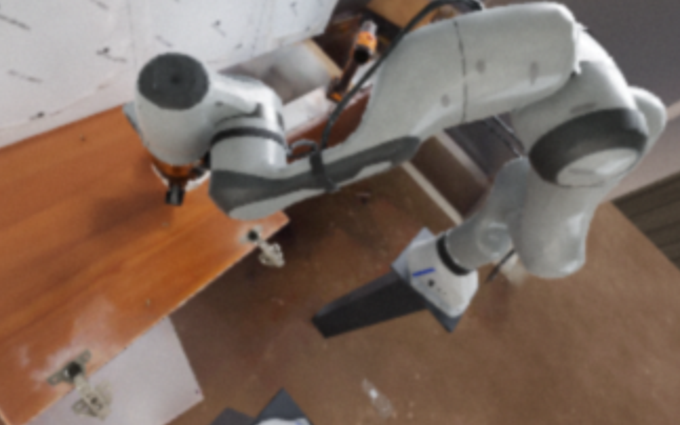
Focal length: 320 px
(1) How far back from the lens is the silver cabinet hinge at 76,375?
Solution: 496 mm
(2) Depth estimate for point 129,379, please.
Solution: 851 mm
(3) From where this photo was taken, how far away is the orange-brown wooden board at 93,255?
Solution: 578 mm
